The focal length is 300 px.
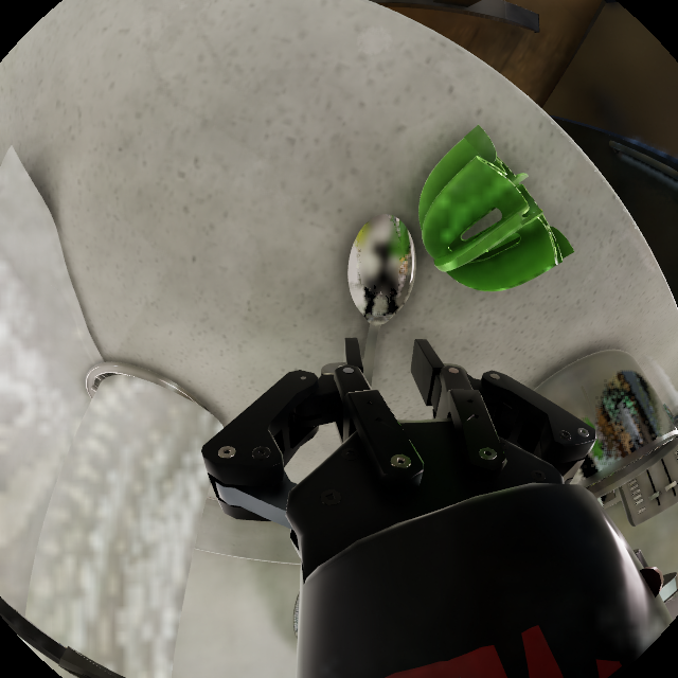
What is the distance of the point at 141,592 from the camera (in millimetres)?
109

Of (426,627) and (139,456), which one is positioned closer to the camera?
(426,627)

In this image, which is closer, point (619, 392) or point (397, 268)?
point (397, 268)

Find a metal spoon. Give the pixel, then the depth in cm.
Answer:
(392,270), 13.3 cm

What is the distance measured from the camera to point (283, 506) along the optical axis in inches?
2.75

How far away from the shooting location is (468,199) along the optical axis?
0.084 metres

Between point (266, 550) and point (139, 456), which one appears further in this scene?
point (266, 550)

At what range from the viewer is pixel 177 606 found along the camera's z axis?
0.428 ft

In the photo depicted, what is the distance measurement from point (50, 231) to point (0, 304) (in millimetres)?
101

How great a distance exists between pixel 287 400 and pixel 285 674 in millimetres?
601

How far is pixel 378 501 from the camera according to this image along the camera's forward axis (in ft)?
0.217

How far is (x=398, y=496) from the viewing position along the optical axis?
6.8 centimetres

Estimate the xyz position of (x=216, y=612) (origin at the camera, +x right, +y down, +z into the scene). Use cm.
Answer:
(-21.0, 47.1, 33.5)

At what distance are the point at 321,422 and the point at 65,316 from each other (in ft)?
0.678

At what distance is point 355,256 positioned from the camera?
5.30 inches

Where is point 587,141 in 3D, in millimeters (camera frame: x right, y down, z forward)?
(608, -484, 443)

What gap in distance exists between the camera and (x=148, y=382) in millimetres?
198

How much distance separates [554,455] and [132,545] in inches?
8.82
